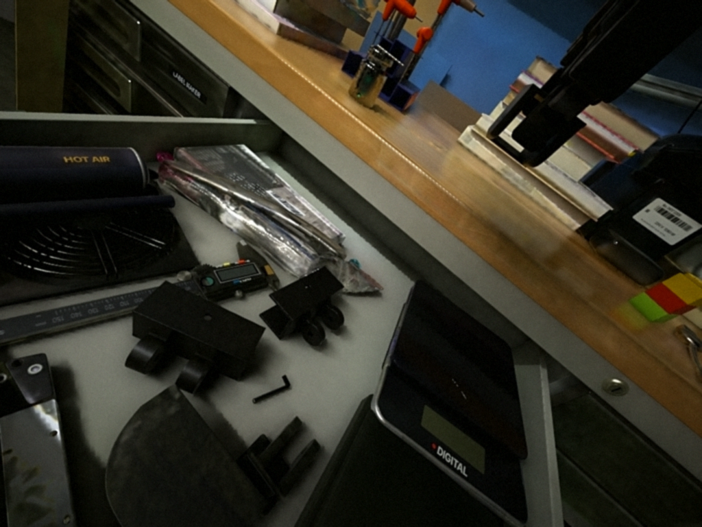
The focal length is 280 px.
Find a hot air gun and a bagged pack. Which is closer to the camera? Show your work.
Hot air gun: at (67, 164), depth ≈ 21.2 cm
Bagged pack: at (263, 216), depth ≈ 31.3 cm
Depths: 21.2 < 31.3
Answer: hot air gun
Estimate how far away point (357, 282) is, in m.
0.327
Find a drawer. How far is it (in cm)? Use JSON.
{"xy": [198, 89], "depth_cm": 41.3}
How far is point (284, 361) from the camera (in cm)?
24.1
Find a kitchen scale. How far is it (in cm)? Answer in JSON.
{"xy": [467, 397], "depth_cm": 26.4}
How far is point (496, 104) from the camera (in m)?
0.910
